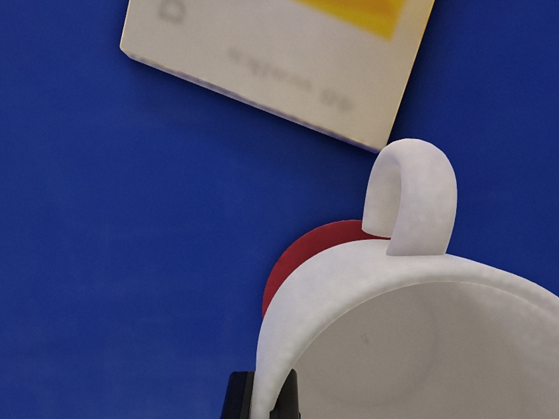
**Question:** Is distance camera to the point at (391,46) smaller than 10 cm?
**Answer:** No

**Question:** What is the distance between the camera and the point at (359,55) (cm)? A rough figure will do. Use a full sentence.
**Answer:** As far as I can tell, the point at (359,55) is 19 cm from the camera.

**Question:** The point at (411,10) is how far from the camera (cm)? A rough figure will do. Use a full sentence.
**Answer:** The camera is separated from the point at (411,10) by 19 cm.

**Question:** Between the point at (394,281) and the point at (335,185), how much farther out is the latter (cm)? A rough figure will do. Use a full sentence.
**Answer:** The depth of the point at (335,185) exceeds that of the point at (394,281) by 11 cm.

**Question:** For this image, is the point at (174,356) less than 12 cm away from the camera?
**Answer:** No

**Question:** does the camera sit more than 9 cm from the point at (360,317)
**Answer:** Yes

